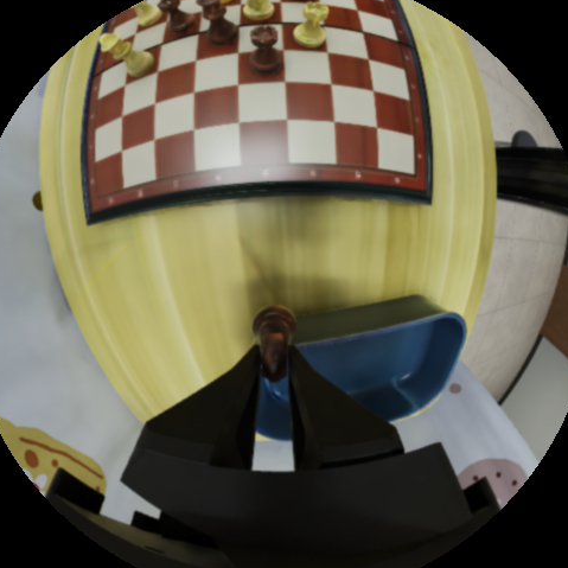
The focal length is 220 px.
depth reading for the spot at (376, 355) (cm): 24
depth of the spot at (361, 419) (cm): 4
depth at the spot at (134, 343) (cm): 23
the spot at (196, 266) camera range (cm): 19
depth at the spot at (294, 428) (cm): 8
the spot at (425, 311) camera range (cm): 17
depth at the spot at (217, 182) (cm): 14
